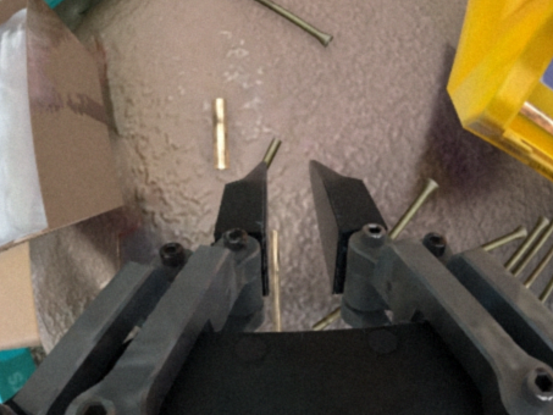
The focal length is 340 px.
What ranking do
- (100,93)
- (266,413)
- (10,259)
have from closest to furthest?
(266,413) < (10,259) < (100,93)

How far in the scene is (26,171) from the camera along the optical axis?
4.48 inches

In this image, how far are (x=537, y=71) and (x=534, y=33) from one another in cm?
1.4

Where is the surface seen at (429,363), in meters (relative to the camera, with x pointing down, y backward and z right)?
(0.022, -0.043, 0.022)

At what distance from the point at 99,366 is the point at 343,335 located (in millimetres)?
36

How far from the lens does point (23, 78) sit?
4.55 inches

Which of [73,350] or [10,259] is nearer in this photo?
[73,350]

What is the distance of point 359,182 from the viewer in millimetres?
98

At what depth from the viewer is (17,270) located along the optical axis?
10.6cm

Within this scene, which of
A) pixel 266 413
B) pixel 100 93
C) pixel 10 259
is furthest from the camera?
pixel 100 93

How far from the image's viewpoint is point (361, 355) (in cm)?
4.6

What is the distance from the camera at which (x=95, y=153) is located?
0.531 feet

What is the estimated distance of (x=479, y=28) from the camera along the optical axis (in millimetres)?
137

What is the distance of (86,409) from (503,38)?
0.532ft

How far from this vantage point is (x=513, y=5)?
10.0 cm

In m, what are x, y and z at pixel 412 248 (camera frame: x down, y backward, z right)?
(0.007, -0.057, 0.024)

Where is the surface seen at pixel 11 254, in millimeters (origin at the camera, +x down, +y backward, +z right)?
(18, -106, -104)

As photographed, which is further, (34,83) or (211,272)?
(34,83)

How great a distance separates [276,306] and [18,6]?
20.8 centimetres

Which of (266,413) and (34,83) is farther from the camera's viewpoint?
(34,83)

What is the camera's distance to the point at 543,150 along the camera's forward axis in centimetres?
12.4

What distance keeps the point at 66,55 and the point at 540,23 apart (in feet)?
0.681

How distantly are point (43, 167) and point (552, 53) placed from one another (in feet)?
0.619
